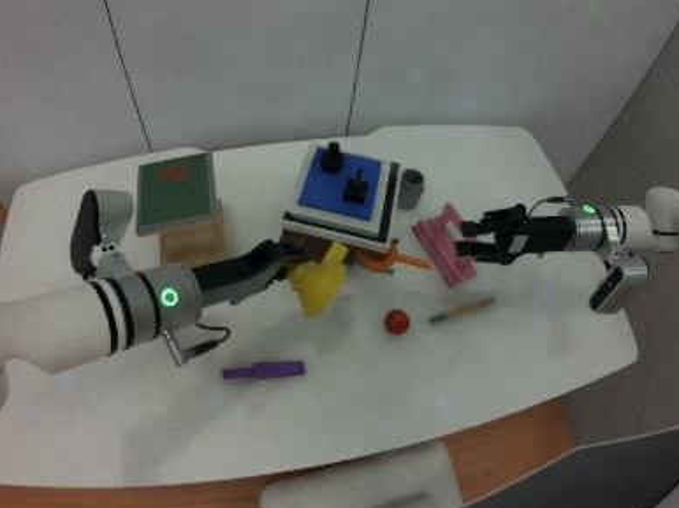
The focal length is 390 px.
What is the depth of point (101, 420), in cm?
48.9
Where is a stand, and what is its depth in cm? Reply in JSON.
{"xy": [305, 220], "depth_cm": 49.7}
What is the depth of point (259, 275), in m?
0.36
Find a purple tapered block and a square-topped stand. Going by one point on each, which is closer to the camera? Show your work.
Purple tapered block: pixel (289, 370), depth: about 53.0 cm
Square-topped stand: pixel (196, 250), depth: about 58.5 cm
Depths: 53.0 < 58.5
Closer: purple tapered block
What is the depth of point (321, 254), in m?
0.60
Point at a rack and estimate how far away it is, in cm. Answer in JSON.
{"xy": [430, 236], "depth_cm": 62.9}
